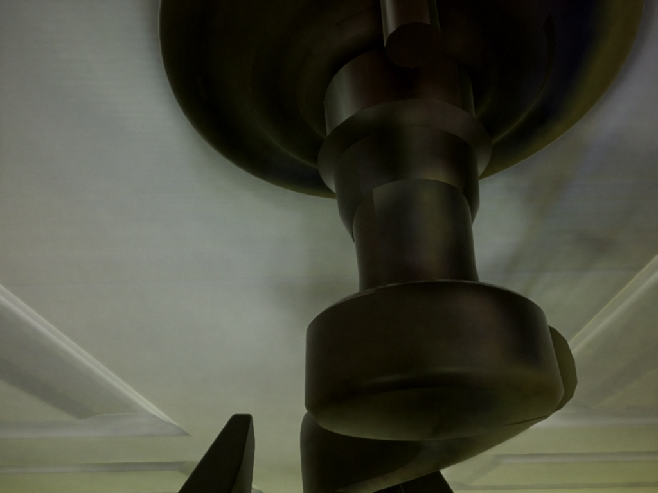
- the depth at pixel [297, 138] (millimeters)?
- 87 mm
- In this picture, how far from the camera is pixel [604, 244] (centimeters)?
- 13.9 cm
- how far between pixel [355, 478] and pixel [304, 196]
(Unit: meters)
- 0.056 m
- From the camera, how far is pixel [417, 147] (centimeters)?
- 6.3 cm
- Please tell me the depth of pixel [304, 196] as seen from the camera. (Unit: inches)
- 4.7 in
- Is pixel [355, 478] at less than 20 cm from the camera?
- Yep
